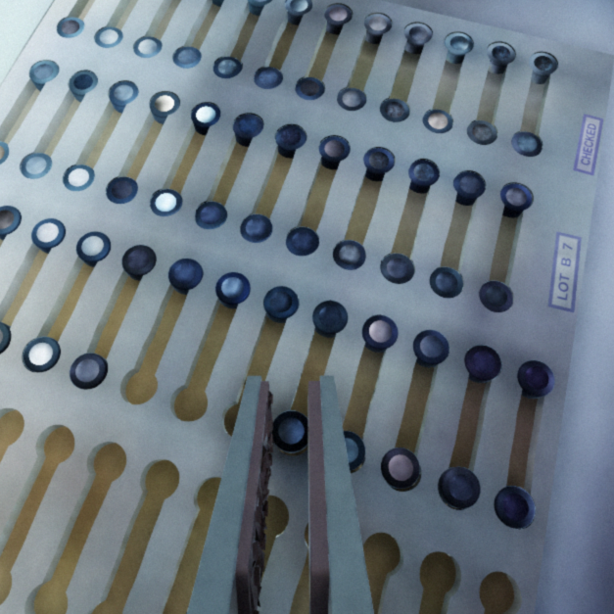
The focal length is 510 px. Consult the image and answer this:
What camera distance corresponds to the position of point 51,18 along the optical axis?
0.193 m

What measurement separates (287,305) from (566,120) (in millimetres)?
119

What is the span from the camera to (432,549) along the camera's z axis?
134 mm

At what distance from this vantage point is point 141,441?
0.143 m

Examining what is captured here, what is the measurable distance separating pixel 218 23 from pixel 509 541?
0.653 ft

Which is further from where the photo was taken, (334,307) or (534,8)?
(534,8)

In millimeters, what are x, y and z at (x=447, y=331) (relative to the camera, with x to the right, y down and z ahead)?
(42, 7, 154)

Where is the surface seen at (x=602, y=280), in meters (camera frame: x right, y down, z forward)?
(0.097, -0.009, 0.167)

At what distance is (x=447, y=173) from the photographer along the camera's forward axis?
0.172 metres

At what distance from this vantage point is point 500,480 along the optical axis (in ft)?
0.460

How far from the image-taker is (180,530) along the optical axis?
13.5 centimetres

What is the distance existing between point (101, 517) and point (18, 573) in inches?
0.94

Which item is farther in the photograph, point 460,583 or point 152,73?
point 152,73

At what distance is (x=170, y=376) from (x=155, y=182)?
66 millimetres

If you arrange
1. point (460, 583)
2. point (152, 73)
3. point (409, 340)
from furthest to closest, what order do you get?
point (152, 73) → point (409, 340) → point (460, 583)

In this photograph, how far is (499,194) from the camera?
17.0 cm

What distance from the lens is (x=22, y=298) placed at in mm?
161

